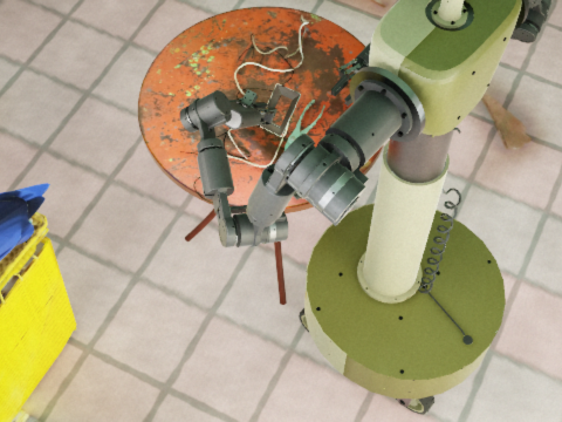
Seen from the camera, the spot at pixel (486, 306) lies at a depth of 2.5 m.
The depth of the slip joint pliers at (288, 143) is 2.3 m.
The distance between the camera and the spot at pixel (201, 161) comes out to 1.8 m.
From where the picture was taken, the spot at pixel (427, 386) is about 2.4 m away.
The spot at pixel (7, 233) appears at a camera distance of 2.2 m.
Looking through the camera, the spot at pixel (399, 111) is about 1.6 m away.
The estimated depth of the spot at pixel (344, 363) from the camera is 2.5 m.
